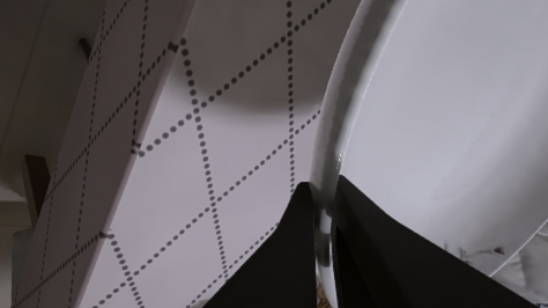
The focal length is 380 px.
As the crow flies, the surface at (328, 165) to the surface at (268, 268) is 3 cm.
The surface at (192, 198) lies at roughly 22 cm from the camera.
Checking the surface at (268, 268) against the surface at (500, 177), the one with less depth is the surface at (268, 268).
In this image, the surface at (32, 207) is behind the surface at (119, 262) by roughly 52 cm.
